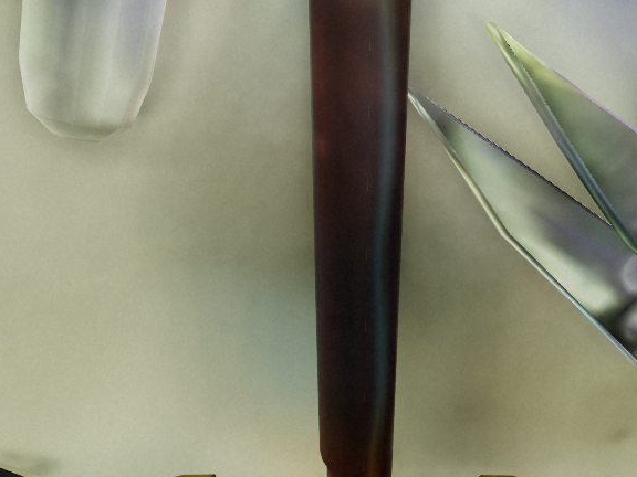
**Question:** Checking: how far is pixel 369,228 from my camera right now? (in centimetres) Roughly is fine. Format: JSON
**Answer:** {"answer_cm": 8}

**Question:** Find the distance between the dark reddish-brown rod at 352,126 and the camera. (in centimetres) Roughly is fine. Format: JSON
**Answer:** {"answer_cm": 8}

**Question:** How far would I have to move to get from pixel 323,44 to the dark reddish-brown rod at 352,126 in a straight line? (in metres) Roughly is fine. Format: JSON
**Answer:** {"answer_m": 0.01}

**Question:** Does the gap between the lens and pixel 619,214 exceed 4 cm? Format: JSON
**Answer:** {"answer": true}

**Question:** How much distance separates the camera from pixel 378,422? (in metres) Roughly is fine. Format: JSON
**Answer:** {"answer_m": 0.10}

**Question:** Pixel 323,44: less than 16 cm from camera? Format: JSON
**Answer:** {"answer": true}

